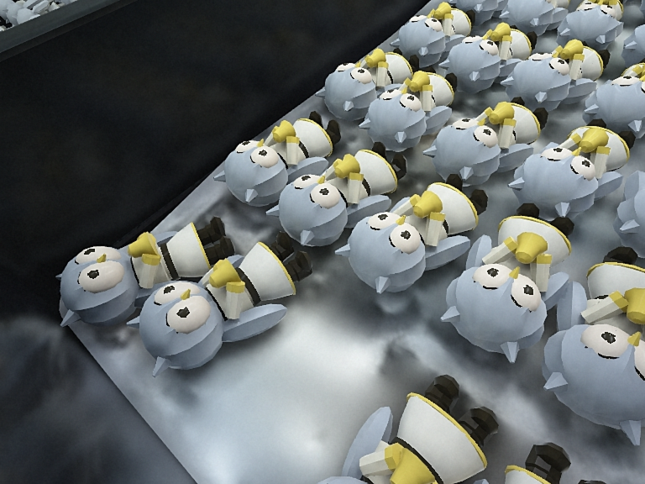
Is the camera more than 0.079 m away from the spot at pixel column 516, row 70?
Answer: Yes.
Check which of the spot at pixel column 170, row 112 and the spot at pixel column 439, row 260 is farther from the camera.
Answer: The spot at pixel column 170, row 112.
I need to know which is nearer the camera, the spot at pixel column 410, row 415 or the figurine at column 458, row 149.
Answer: The spot at pixel column 410, row 415.
Depth comparison between the spot at pixel column 453, row 460 and the spot at pixel column 96, row 343: which is farther?
Answer: The spot at pixel column 96, row 343.
What's the distance to the spot at pixel column 538, row 124 from the camera position? No need to be exact.
Answer: Approx. 0.17 m.
